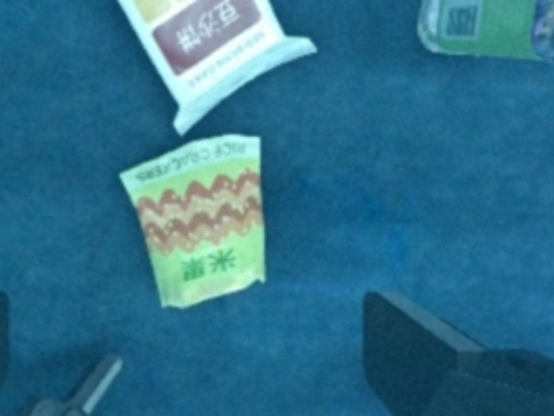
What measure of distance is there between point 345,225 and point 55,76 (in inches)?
8.40

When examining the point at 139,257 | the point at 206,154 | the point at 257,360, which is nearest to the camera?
the point at 206,154

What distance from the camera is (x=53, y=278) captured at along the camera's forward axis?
1.039ft

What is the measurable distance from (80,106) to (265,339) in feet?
0.686

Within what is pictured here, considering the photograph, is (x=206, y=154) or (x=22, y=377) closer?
(x=206, y=154)

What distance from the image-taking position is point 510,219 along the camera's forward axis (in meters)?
0.363

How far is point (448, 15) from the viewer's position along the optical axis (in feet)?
0.872

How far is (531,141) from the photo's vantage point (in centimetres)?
34.5

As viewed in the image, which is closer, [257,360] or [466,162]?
[466,162]

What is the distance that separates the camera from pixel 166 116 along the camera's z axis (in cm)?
29.2

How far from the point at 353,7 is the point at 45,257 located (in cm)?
25.7

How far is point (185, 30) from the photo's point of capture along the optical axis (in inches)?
9.80

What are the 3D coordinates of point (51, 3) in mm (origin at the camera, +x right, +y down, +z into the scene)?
(-135, -122, 253)

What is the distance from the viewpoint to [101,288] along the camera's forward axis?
0.326m

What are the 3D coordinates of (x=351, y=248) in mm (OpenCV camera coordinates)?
(45, 25, 350)

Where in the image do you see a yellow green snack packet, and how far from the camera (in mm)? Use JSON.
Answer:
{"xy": [171, 200], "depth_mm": 288}

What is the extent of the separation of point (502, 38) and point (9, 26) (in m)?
0.260

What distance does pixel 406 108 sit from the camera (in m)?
0.321

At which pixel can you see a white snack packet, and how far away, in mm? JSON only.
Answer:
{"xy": [210, 26], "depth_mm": 251}
